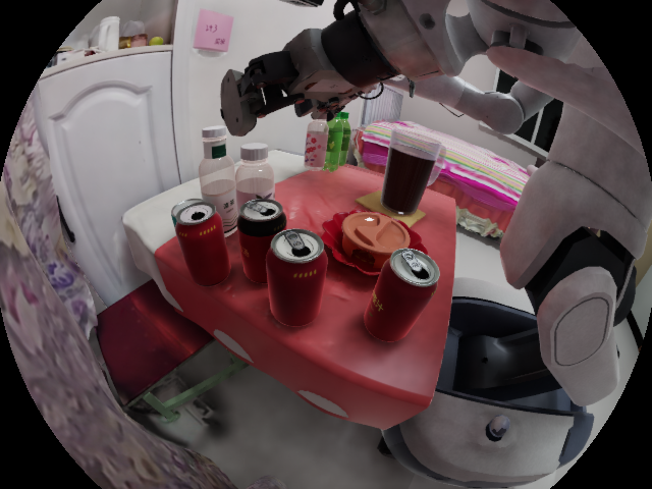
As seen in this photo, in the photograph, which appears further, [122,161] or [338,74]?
[122,161]

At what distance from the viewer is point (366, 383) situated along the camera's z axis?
0.756 ft

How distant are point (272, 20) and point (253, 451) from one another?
146.2 centimetres

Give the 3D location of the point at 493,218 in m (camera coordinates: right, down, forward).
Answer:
(1.159, -0.180, 1.280)

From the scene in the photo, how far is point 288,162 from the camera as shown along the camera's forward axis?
790 millimetres

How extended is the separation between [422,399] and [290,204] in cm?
47.3

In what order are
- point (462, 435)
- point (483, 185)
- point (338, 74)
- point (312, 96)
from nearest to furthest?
1. point (338, 74)
2. point (312, 96)
3. point (462, 435)
4. point (483, 185)

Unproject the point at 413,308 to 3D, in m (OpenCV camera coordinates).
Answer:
(0.091, 0.067, 0.222)

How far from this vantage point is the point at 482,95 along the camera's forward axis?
1.180 ft

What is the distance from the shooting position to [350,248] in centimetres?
38.3

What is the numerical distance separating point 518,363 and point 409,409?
18.27 inches

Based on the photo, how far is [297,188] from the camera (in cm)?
60.9

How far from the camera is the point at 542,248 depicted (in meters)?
0.201

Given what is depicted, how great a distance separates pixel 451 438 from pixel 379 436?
33.4cm

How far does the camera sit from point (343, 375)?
0.782ft

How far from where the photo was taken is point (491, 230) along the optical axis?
1348 millimetres

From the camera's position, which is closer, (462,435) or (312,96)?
(312,96)

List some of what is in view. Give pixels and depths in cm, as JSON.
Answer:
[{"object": "orange container", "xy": [382, 236], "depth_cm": 40.9}, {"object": "red can", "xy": [305, 257], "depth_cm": 22.3}, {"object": "clear jug", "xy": [415, 154], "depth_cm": 43.4}]
